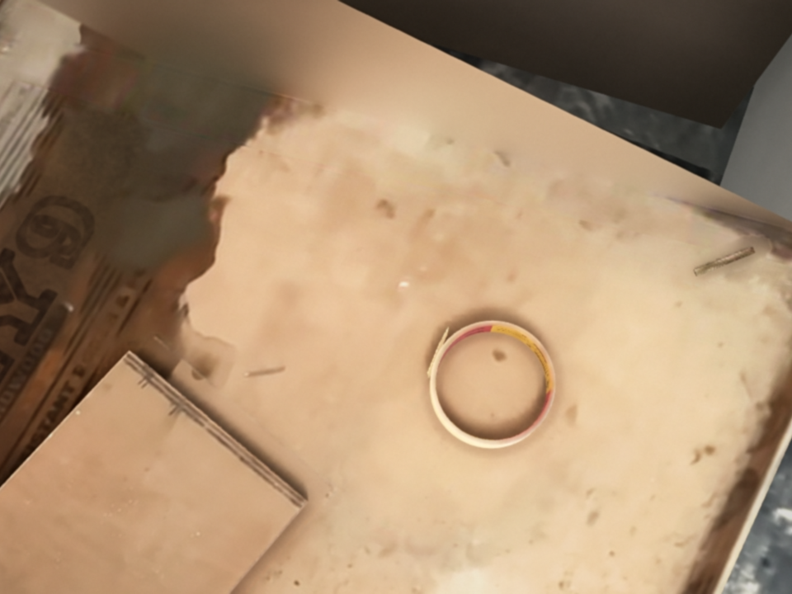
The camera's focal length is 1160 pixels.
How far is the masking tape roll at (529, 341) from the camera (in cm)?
78.8
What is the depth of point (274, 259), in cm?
82.3
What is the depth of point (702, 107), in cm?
147.4
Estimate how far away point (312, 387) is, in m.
0.807
